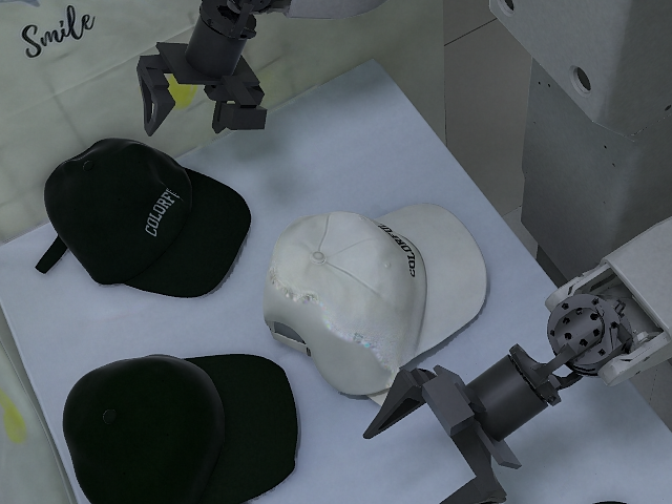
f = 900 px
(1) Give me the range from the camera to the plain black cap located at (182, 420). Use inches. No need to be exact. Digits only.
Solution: 37
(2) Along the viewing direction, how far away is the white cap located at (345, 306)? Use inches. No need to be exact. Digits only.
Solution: 36
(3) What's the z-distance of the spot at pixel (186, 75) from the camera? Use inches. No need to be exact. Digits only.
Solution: 38
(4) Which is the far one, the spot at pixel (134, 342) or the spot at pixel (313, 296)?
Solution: spot at pixel (134, 342)
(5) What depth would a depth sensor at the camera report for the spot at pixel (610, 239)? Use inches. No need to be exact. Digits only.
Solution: 43
